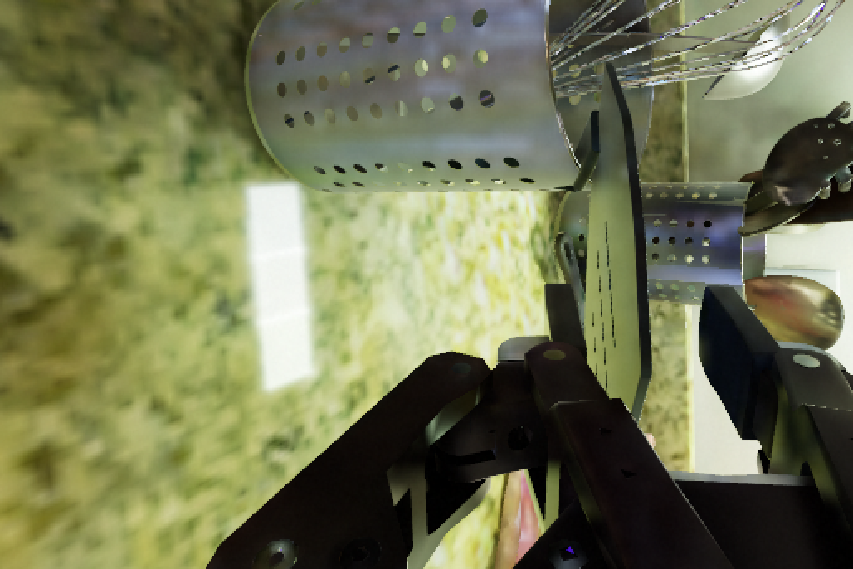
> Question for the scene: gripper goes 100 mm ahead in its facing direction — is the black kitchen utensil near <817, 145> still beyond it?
Yes.
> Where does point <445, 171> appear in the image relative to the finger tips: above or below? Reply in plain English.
Point <445, 171> appears above the finger tips in the image.
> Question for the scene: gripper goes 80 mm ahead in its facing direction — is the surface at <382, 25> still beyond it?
Yes.
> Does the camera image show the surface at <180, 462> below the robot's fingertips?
Yes.
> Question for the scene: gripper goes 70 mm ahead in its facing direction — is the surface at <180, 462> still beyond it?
Yes.
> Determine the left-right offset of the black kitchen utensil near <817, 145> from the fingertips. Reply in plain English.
The sideways correction needed to align the end effector with the black kitchen utensil near <817, 145> is 204 mm right.
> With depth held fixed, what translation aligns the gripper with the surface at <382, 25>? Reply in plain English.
In the wrist camera view, aligning the jaws with the surface at <382, 25> takes a move of 93 mm left and 79 mm up.
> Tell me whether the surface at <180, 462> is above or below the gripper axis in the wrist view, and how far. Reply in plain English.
The up/down move of the end effector in its own frame that lines it up with the surface at <180, 462> is 125 mm down.
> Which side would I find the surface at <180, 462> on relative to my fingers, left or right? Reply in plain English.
From the hand's current position, the surface at <180, 462> is to the left.
